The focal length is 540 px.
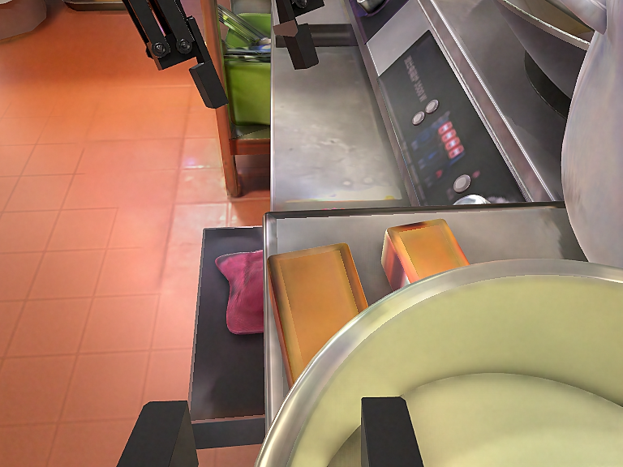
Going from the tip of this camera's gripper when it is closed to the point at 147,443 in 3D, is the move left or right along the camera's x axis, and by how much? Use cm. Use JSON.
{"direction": "left", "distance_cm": 1.9}

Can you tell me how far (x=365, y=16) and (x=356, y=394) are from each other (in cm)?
71.3

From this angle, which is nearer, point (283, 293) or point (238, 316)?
point (283, 293)

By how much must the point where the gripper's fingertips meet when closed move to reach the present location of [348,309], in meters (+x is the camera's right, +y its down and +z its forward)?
(0.018, -0.010, 0.091)

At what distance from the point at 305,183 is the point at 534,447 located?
54.8cm

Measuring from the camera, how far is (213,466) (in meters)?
0.960

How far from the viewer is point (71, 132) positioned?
1.669 metres

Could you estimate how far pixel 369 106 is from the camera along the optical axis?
77.7 cm

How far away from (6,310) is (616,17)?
1309 millimetres

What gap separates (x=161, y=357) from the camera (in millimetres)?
1115

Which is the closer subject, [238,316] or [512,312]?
[512,312]

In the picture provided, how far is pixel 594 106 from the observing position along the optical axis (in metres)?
0.175

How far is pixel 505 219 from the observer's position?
24.9 cm

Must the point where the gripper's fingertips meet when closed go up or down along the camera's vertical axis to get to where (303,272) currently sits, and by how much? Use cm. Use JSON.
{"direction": "up", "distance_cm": 2.1}

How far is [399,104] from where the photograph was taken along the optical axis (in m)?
0.584

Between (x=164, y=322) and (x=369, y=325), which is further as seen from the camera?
(x=164, y=322)

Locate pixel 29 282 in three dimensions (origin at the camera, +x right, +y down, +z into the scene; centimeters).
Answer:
(-65.4, 11.4, 125.2)

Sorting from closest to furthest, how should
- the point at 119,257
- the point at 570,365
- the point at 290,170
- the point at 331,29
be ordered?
the point at 570,365, the point at 290,170, the point at 331,29, the point at 119,257

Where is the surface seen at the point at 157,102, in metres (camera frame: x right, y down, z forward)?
(-0.510, -0.435, 1.791)

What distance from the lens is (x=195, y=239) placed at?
1.351m

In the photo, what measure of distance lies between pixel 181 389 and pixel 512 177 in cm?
84.0

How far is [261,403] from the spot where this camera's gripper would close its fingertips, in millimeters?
330

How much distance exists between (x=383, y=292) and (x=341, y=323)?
44 millimetres

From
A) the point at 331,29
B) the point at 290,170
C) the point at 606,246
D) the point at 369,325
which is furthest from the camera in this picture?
the point at 331,29

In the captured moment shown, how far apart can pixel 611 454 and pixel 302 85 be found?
751 millimetres

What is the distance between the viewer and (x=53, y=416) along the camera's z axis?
3.360ft

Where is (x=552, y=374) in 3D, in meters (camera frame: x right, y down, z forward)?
(0.060, 0.036, 0.135)
